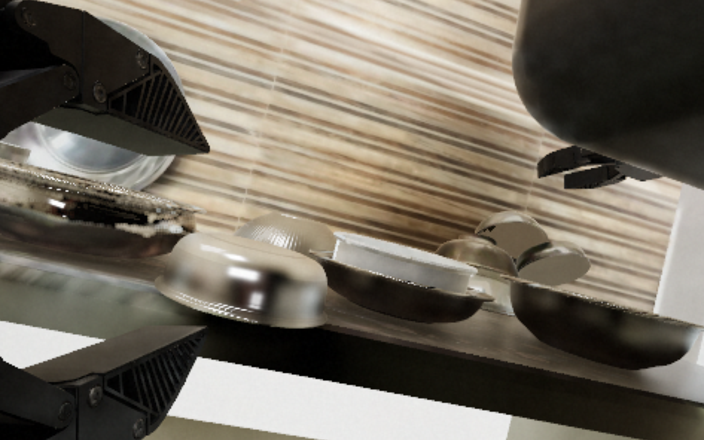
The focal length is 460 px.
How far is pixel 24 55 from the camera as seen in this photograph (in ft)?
0.355

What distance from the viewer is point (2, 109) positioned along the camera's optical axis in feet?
0.302

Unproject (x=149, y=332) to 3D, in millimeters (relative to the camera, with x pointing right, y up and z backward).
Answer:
(-77, -42, -173)

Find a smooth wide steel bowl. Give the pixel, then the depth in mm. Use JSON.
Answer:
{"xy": [606, 327], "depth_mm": 396}

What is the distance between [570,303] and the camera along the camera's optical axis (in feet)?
1.343

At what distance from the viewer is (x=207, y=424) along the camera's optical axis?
2.486ft

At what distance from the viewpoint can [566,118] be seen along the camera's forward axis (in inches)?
6.77

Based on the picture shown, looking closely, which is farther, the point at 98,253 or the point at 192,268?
the point at 98,253

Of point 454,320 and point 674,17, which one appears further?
point 454,320

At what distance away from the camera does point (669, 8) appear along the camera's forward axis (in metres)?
0.124

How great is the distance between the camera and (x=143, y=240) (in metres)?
0.315

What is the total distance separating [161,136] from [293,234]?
408 millimetres

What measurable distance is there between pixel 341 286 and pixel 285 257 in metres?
0.116

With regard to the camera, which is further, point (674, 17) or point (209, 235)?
point (209, 235)

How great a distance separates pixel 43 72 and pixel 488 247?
25.79 inches

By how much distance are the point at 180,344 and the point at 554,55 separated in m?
0.165

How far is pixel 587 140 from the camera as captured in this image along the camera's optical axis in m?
0.177

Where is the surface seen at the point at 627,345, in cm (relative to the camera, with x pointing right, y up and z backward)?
(23.1, -10.6, -39.5)
